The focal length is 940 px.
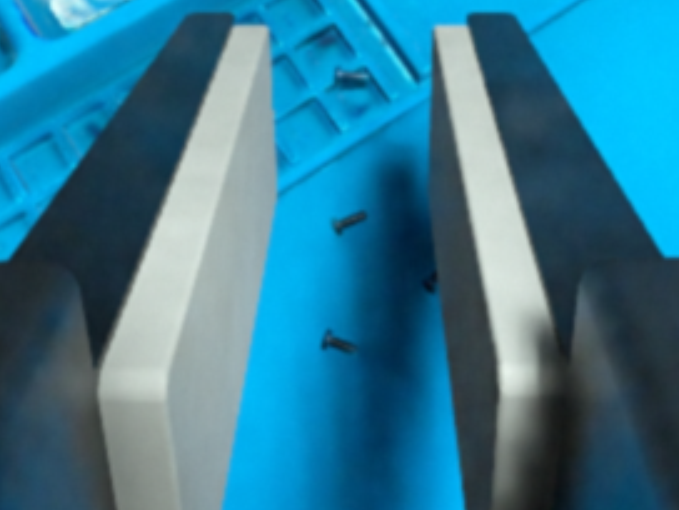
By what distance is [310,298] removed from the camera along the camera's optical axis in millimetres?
110

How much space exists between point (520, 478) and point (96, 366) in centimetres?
2.0

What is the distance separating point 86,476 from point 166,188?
20 millimetres

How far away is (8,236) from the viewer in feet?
0.370

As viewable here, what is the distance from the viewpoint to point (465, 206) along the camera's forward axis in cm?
5.5

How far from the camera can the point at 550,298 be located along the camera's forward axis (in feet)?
0.150

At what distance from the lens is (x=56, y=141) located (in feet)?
0.378

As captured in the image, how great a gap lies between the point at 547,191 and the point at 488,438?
0.016 m

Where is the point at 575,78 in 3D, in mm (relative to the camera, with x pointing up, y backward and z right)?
(22, -114, 29)

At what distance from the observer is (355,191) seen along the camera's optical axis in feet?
0.368

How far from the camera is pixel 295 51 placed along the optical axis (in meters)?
0.115

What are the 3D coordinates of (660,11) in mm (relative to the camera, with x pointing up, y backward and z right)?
(31, -116, 41)

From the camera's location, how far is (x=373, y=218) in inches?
4.39

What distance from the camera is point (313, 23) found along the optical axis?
4.61 inches

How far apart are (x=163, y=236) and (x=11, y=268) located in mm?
14

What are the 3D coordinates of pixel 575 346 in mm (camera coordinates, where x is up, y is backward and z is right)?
(-4, -40, 10)
